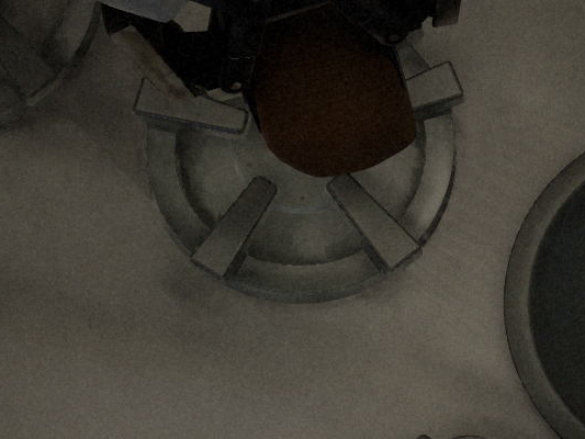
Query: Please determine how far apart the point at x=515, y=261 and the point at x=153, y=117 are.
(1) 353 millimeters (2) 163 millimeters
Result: 2
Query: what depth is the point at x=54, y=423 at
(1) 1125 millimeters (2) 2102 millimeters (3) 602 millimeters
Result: 1
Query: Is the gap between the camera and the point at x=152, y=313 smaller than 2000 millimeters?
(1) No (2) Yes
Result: 2
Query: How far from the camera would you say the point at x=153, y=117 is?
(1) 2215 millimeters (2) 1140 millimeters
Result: 2
